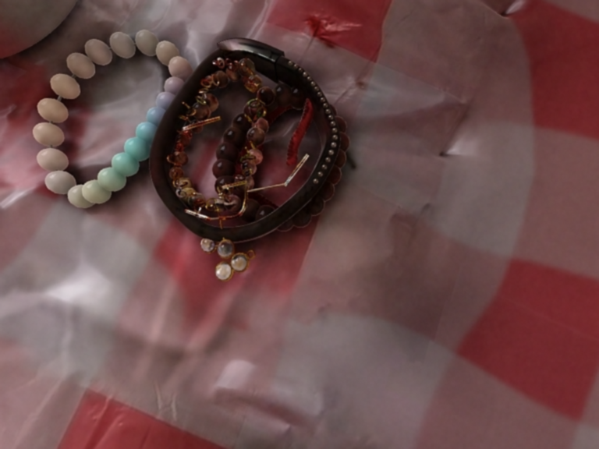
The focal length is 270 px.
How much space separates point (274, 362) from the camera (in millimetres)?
103

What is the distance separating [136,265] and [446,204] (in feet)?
0.424

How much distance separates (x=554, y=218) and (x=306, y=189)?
10.6 centimetres

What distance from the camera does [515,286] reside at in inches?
4.22

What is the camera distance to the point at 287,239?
0.109 metres

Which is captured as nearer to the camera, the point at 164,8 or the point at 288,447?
the point at 288,447

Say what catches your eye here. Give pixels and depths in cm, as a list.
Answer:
- beaded bracelet [139, 148]: 10.2 cm
- black studded bracelet [167, 127]: 10.3 cm

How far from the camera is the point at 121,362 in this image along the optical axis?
101 mm

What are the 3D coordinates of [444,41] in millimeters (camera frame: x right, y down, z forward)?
(67, -85, 123)

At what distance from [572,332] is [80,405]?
0.191 metres

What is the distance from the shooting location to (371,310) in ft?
0.345

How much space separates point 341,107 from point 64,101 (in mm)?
122

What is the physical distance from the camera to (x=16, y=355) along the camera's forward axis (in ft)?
0.326

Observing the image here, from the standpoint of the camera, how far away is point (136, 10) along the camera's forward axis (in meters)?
0.122

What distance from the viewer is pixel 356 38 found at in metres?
0.120

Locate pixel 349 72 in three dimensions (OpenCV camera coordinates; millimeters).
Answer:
(22, -67, 118)
